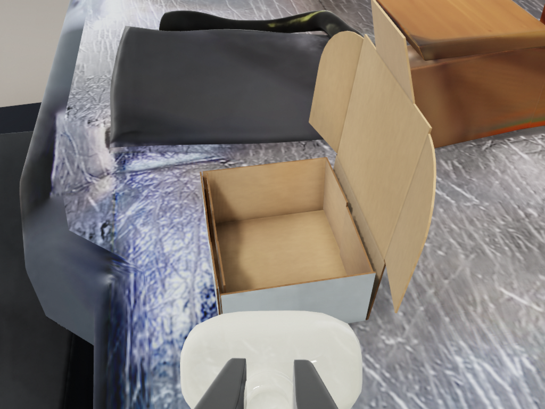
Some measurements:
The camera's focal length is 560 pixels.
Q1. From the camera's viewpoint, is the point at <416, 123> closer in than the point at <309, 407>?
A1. No.

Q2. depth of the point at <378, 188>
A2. I'd say 20.3 cm.

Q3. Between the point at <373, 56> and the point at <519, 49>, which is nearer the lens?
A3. That's the point at <373, 56>.

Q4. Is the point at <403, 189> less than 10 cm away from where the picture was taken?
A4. No.

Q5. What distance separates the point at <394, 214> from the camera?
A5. 19.0 cm from the camera.

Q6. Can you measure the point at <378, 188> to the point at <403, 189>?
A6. Close to 2.1 cm.

